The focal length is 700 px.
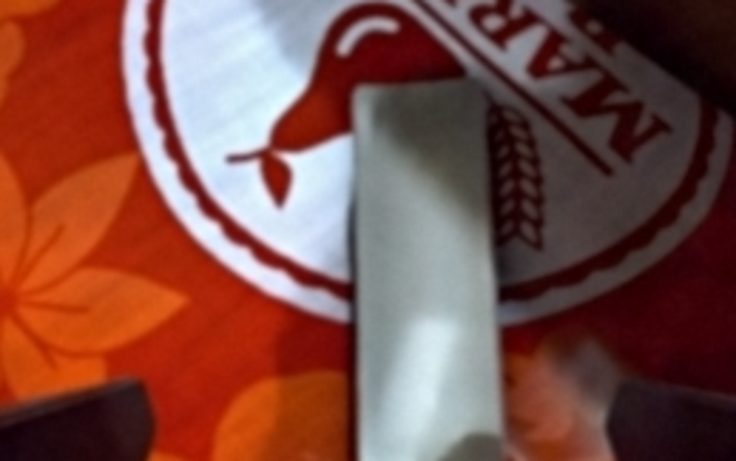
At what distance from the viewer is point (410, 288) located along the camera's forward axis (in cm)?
15.4

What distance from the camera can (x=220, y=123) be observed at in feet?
0.59

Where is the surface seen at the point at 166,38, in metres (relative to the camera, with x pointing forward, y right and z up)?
(0.187, -0.053, 0.048)

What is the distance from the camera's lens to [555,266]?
16.2cm

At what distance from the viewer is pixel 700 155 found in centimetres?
18.9

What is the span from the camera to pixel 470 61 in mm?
189

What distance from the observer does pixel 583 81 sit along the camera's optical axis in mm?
192

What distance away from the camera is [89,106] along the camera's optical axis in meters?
0.18

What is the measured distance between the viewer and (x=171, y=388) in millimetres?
153

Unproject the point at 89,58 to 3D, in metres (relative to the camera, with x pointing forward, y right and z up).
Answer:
(0.181, -0.071, 0.042)

